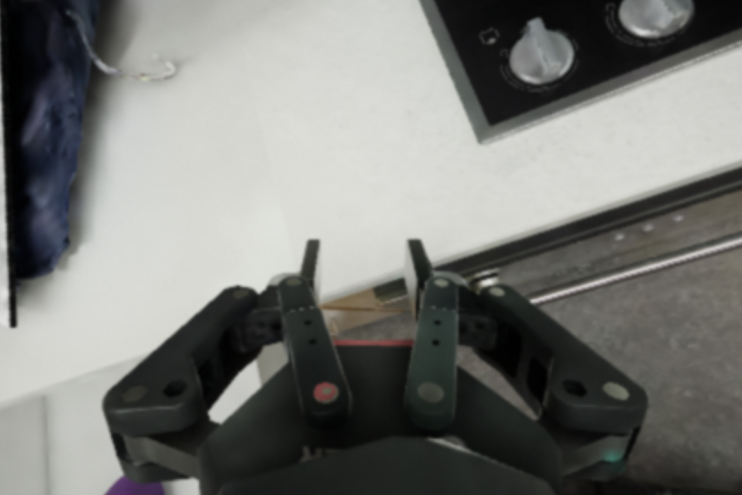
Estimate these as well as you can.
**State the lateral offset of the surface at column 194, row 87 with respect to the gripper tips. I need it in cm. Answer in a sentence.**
It's 16 cm to the left.

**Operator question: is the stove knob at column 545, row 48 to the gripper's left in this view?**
no

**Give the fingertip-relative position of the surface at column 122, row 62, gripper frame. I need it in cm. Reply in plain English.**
Looks like 25 cm to the left, 8 cm up and 29 cm forward.

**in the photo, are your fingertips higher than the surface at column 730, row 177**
No.

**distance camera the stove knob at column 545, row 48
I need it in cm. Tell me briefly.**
Maybe 27 cm.

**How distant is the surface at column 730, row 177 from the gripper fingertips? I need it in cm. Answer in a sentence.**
It's 38 cm.

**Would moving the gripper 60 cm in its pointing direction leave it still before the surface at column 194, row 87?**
no

